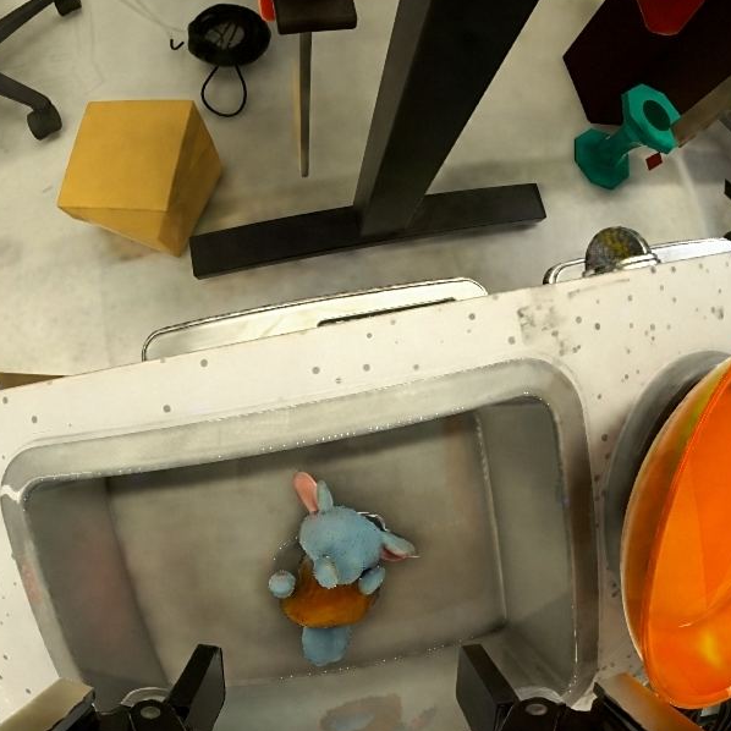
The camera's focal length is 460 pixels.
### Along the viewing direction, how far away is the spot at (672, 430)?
0.138 m

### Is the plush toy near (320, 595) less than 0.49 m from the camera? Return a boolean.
True

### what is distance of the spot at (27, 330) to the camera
0.675 m

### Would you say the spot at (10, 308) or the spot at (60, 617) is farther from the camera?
The spot at (10, 308)

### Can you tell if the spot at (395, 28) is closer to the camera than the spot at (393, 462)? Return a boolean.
False

